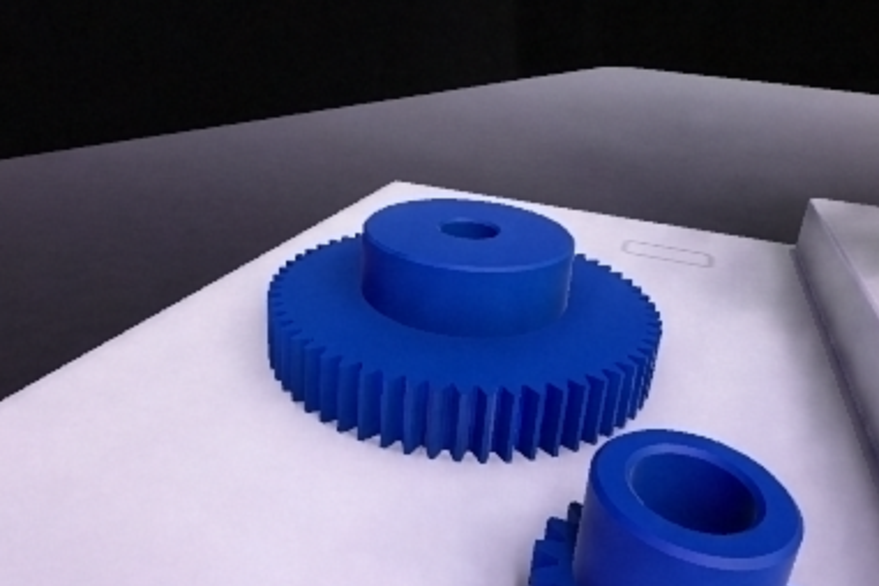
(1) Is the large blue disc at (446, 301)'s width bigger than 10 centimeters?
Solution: Nope.
